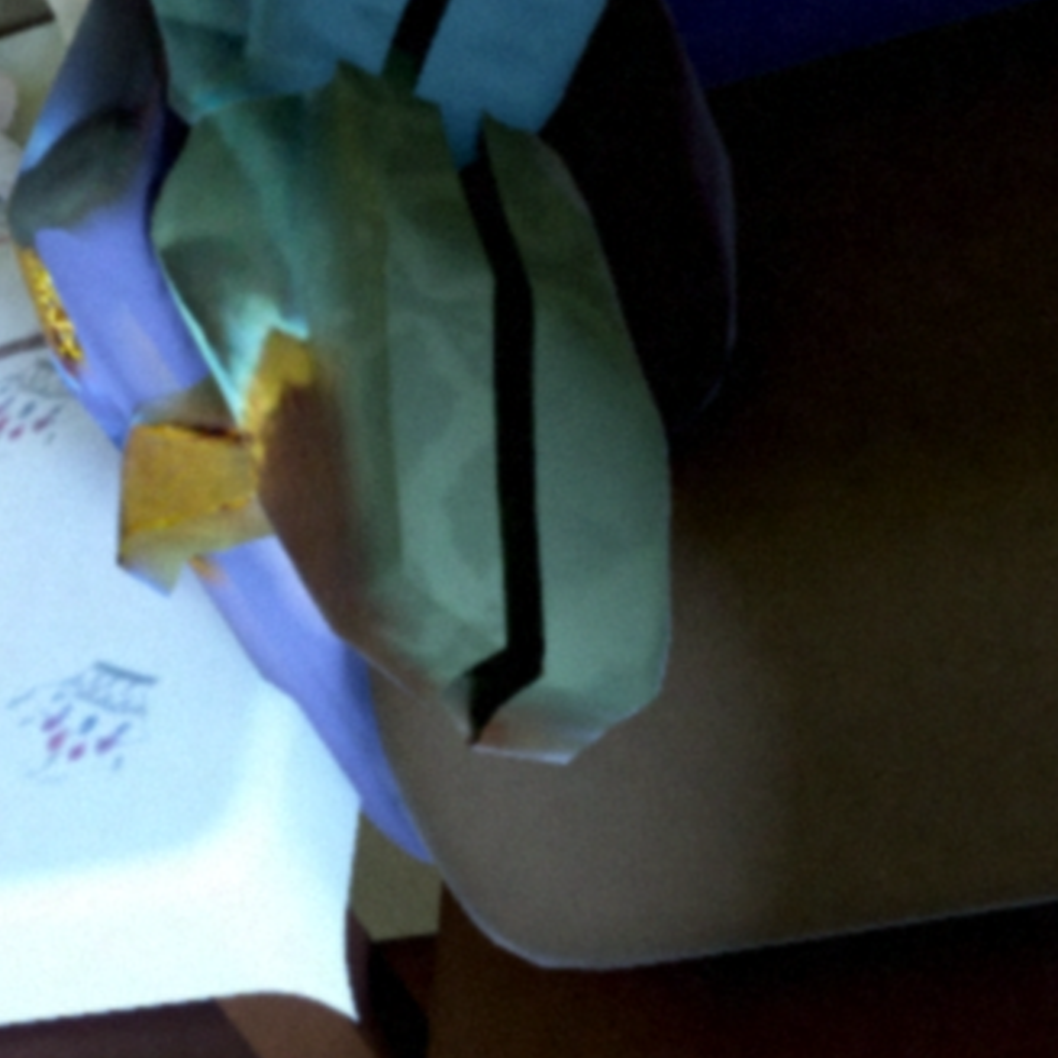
Can you tell whether the green garment located at 511,479 is broader than 20 cm?
Answer:
No
Along whichever side is longest, how long is the green garment located at 511,479 (cm)? Leave out the unit.
Answer:
18.4
